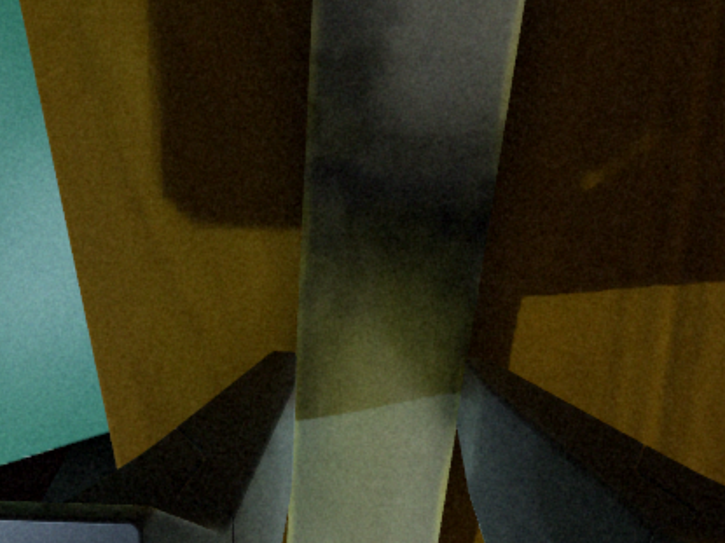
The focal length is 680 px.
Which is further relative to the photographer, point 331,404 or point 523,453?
point 331,404

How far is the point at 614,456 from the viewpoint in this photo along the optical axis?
0.242 ft

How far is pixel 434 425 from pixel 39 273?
391 millimetres

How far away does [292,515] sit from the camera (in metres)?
0.115

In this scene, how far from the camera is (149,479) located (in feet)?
0.200

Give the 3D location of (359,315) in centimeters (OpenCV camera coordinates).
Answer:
(-0.1, 0.7, 10.2)

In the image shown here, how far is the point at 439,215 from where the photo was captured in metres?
0.097

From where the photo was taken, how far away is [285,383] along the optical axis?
0.090 m

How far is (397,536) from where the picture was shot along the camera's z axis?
0.118 meters

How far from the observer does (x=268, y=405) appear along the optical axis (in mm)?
81

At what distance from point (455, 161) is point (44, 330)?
421 mm

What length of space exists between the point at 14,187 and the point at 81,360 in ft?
0.407

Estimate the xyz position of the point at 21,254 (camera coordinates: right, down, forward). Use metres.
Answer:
(-0.221, -0.011, 0.425)

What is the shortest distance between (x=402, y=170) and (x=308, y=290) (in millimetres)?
22

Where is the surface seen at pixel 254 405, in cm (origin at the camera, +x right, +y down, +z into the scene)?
(-1.3, 1.6, 8.1)

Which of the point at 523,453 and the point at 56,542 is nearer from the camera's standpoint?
the point at 56,542

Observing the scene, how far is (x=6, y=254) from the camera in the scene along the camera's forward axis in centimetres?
42.5

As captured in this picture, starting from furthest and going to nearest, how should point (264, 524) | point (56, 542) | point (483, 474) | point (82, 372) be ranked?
point (82, 372)
point (483, 474)
point (264, 524)
point (56, 542)

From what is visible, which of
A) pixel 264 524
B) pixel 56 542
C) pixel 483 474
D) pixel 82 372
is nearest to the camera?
pixel 56 542

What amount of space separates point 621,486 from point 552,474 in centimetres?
1.0

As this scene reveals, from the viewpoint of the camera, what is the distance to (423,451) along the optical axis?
11.2cm

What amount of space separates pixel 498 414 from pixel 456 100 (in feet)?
0.136

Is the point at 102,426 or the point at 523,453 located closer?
the point at 523,453
